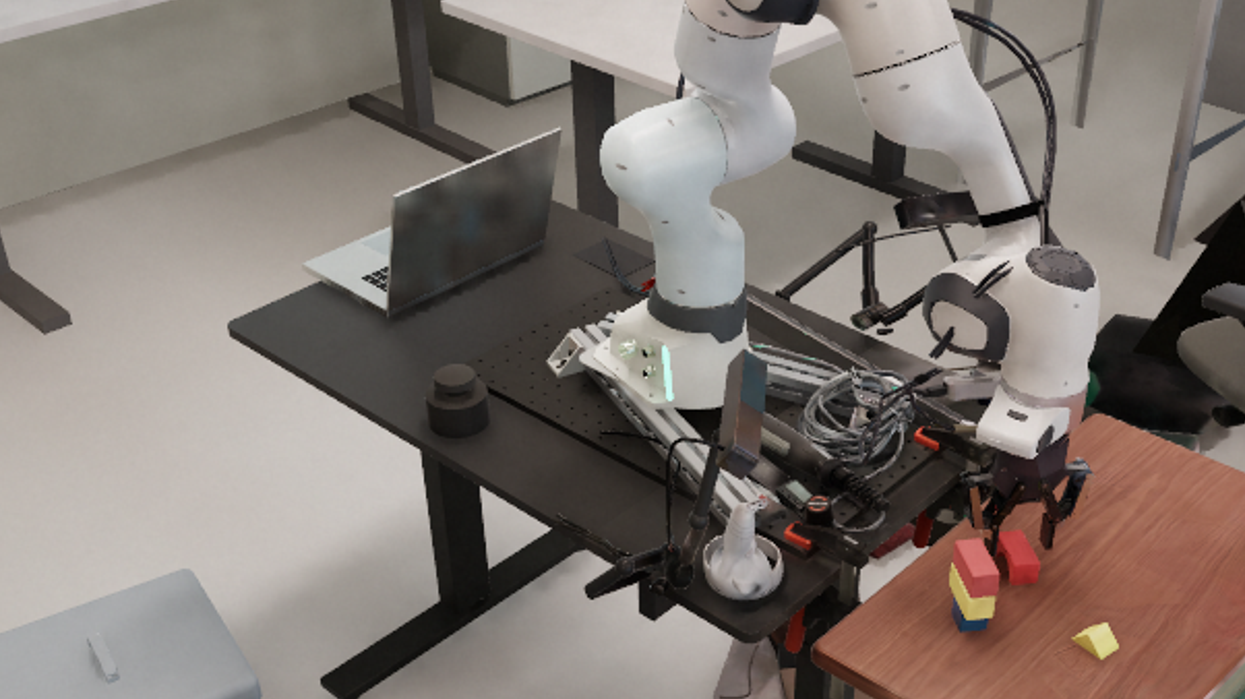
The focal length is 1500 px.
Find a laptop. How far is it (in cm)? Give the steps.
Location: (381, 267)
Endpoints: (329, 285), (553, 180)
Size in pixels = √((553 - 329)² + (285 - 180)²) = 247 px
True size ≈ 37.1 cm
Depth = focal length · true size / size in pixels = 1500 · 37.1 / 247 = 225.3 cm
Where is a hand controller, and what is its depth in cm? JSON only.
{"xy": [731, 553], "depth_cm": 166.2}
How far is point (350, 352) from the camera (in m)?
2.116
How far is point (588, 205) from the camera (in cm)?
336.3
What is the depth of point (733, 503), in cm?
175.8
